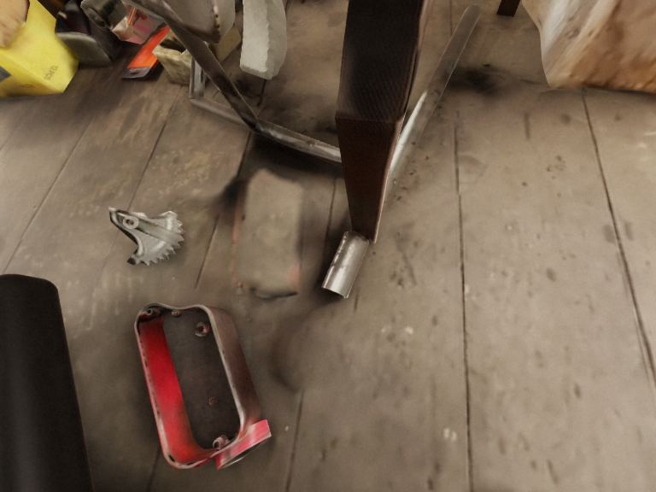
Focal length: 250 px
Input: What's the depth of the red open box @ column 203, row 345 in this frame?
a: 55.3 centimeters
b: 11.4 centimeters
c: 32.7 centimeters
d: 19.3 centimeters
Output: c: 32.7 centimeters
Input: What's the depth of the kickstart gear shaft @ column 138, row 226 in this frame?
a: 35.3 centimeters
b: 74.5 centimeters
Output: a: 35.3 centimeters
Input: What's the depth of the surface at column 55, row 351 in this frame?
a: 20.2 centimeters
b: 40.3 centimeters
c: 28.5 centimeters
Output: c: 28.5 centimeters
